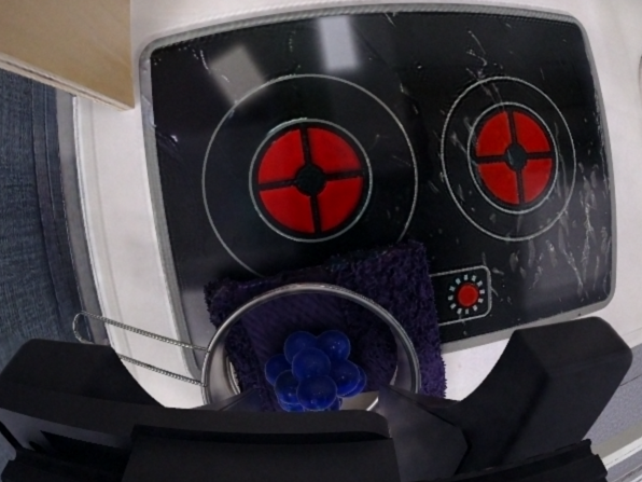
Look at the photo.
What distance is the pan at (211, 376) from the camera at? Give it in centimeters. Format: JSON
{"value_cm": 15.4}

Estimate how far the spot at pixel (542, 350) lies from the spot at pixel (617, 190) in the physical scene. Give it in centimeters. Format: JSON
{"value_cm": 22.7}

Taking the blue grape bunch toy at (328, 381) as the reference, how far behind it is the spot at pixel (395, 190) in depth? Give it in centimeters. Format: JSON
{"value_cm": 3.1}

